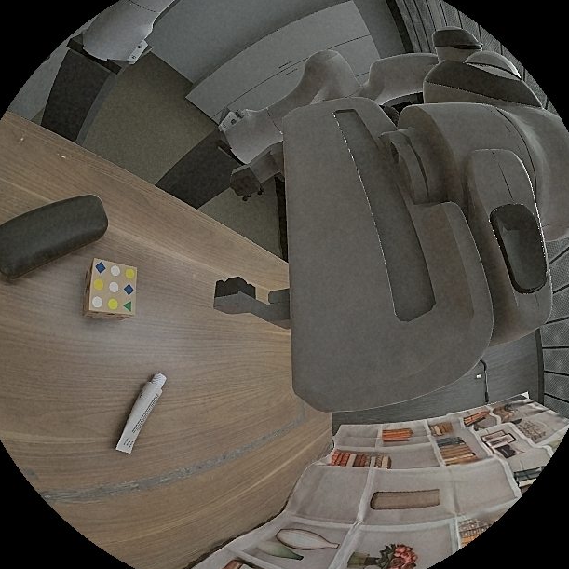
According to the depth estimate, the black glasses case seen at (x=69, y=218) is 16 cm from the camera.
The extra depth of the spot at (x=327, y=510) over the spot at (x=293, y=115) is 18 cm.
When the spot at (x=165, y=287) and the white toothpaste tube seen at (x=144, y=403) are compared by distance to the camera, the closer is the white toothpaste tube seen at (x=144, y=403).
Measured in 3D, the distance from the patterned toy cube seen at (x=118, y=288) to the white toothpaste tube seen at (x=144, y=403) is 14 cm.
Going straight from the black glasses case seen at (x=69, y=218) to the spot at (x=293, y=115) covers 26 cm.
